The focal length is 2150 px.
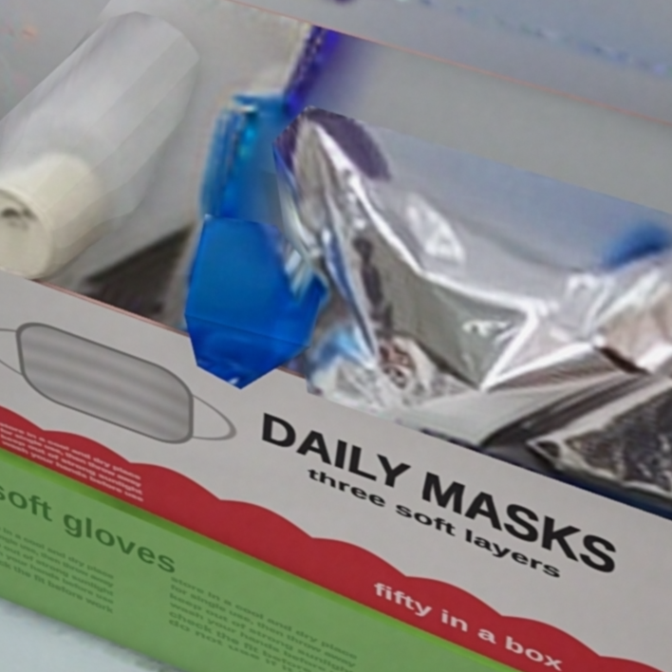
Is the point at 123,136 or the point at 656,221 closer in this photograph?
the point at 656,221

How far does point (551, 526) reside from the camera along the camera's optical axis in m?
0.507

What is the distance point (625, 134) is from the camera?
54.0 centimetres

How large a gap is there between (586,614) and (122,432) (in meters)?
0.127

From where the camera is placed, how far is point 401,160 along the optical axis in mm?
483

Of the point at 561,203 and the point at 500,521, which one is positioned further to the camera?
the point at 500,521

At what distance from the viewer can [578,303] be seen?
462 millimetres

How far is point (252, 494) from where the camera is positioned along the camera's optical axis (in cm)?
55.3

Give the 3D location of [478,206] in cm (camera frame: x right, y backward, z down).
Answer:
(3.2, -47.6, -2.9)

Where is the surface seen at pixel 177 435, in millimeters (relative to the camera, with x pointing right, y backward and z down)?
(-40, -544, 25)

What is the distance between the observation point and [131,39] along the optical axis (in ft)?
1.759

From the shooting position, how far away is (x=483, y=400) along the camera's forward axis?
0.472m

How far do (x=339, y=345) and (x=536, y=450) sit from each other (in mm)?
50

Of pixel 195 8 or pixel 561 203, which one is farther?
pixel 195 8

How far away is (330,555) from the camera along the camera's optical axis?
21.93 inches

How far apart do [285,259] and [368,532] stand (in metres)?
0.096

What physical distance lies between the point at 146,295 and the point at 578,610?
13.1 centimetres
